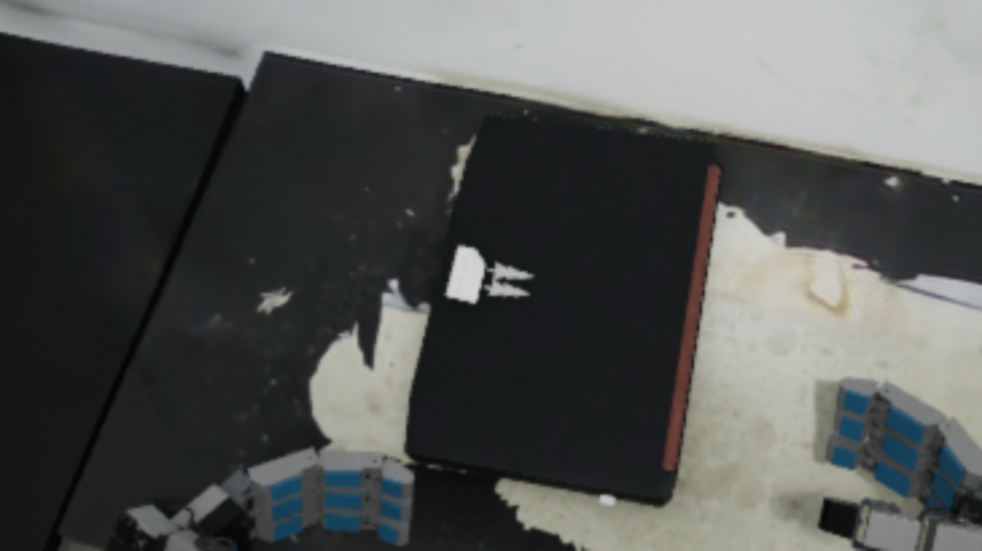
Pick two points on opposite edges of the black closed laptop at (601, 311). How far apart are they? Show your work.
True size ≈ 26.6 cm
Edge pixels: (436, 287), (698, 326)
Size in the image = sqrt((698 - 436)^2 + (326 - 287)^2) = 265 px
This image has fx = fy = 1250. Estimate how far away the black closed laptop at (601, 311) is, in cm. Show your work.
Distance = focal length * true size / size in the image = 1250 * 26.6 / 265 = 125.5 cm
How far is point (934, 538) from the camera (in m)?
0.88
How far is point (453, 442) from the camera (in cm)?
122.0
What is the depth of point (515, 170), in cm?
133.7
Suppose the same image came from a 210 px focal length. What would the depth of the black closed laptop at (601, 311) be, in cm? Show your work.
Distance = focal length * true size / size in the image = 210 * 26.6 / 265 = 21.1 cm
